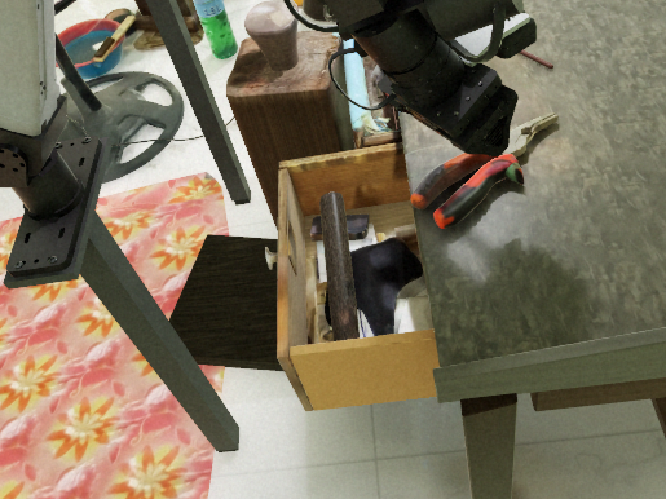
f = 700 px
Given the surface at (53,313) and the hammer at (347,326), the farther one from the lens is the surface at (53,313).
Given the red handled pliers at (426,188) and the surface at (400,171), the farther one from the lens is the surface at (400,171).
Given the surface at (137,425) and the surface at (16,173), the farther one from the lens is the surface at (137,425).
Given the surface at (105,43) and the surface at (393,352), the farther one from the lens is the surface at (105,43).
